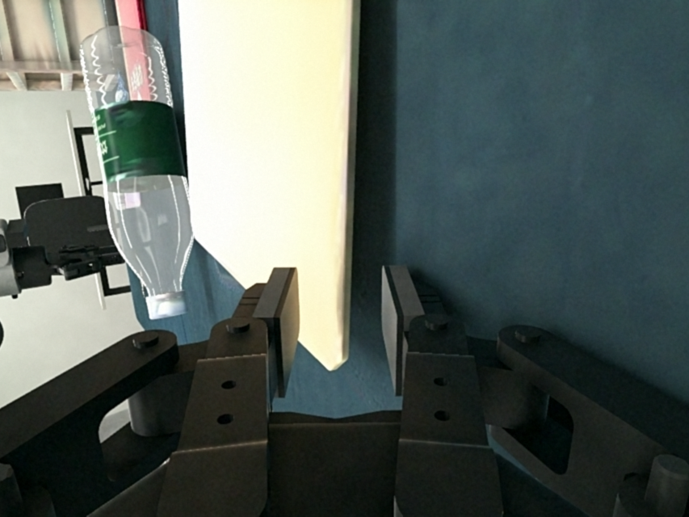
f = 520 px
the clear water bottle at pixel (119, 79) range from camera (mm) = 394
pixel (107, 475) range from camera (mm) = 100
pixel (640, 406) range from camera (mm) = 86
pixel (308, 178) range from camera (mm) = 176
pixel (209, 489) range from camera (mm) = 60
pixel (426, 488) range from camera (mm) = 60
